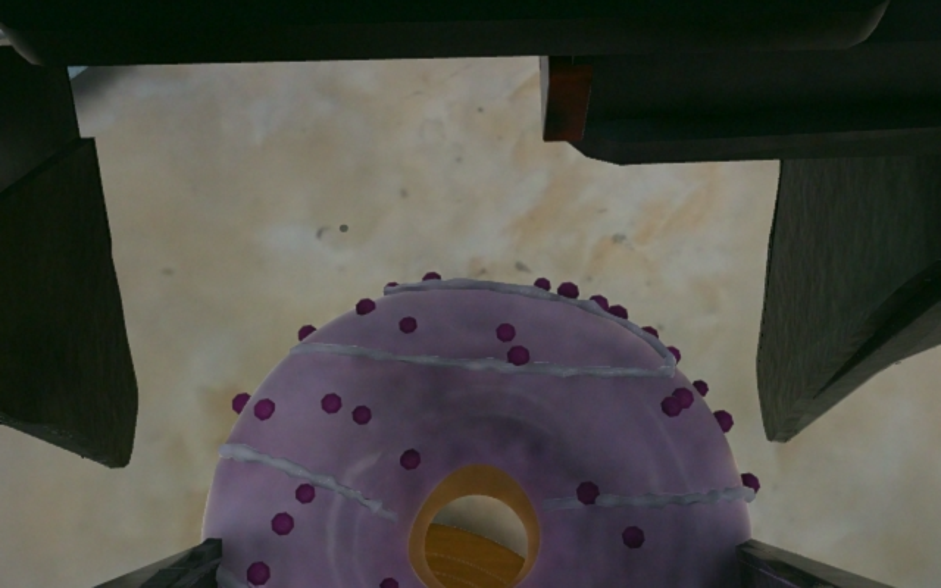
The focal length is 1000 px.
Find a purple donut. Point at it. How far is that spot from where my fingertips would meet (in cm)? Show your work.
Where the fingertips would meet: at (479, 529), depth ≈ 12.3 cm
Purple donut: at (596, 452), depth ≈ 11.5 cm
Forward = object depth - fingertip depth = 11.5 - 12.3 = -0.8 cm
Right of the fingertips ≈ 1.3 cm
Down from the fingertips ≈ -1.1 cm
Total distance = √(forward² + right² + down²) = √((-0.8)² + 1.3² + (-1.1)²) = 1.9 cm
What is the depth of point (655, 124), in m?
0.07
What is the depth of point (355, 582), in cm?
11.1
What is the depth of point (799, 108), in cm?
6.6
